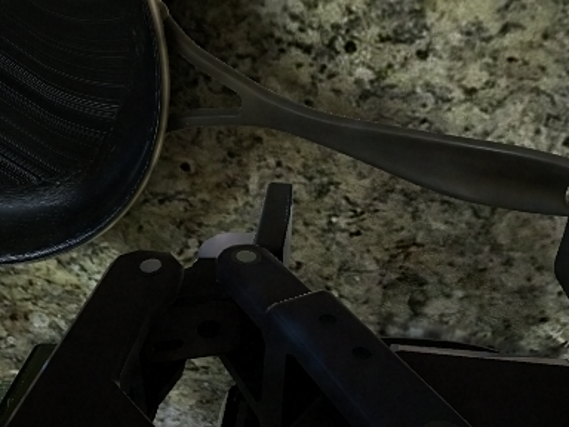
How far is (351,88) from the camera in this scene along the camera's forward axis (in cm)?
30.5

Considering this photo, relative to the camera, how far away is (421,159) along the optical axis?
243 millimetres

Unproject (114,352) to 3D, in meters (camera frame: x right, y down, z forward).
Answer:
(-0.026, 0.022, 0.091)

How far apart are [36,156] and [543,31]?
0.288 meters

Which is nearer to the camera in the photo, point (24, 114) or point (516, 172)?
point (516, 172)

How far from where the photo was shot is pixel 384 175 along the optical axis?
33.4 centimetres

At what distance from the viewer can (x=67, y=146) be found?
1.118 feet

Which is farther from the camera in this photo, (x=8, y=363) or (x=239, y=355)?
(x=8, y=363)

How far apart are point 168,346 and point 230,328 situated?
1.3cm

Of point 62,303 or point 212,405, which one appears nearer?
point 62,303

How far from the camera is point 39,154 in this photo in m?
0.347

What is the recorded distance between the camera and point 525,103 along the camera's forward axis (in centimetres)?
29.9

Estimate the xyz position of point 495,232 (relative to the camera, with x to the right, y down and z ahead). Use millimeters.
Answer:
(129, 11, 348)

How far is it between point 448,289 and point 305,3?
20.6 centimetres

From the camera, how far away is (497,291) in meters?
0.375

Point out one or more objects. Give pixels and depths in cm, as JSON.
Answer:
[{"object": "black pan", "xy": [49, 165], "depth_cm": 35.0}]

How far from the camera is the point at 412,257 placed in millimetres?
366
